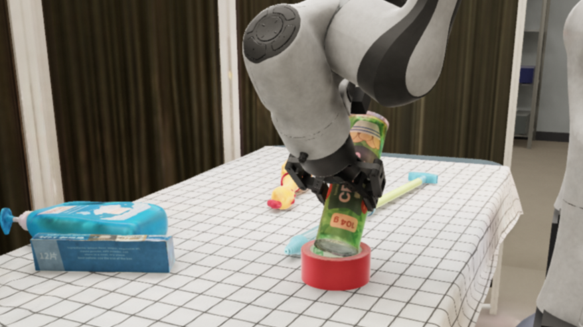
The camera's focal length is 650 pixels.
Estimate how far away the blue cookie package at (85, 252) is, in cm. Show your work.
Physical size ≈ 21.0 cm
Opposite edges: (31, 251), (174, 254)
Size in pixels = √((174 - 31)² + (254 - 251)²) = 143 px
Depth = focal length × physical size / size in pixels = 650 × 21.0 / 143 = 95.5 cm
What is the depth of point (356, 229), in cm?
91.6
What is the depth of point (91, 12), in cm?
176.4
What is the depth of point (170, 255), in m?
0.979
